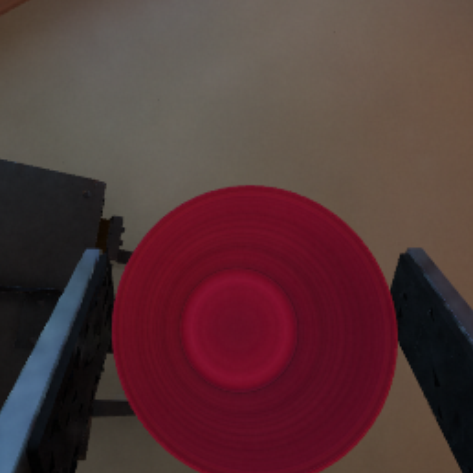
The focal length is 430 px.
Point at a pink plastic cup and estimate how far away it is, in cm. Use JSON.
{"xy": [204, 305], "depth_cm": 19.3}
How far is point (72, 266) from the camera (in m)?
0.236
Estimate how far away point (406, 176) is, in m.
0.372
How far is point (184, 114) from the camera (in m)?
0.393
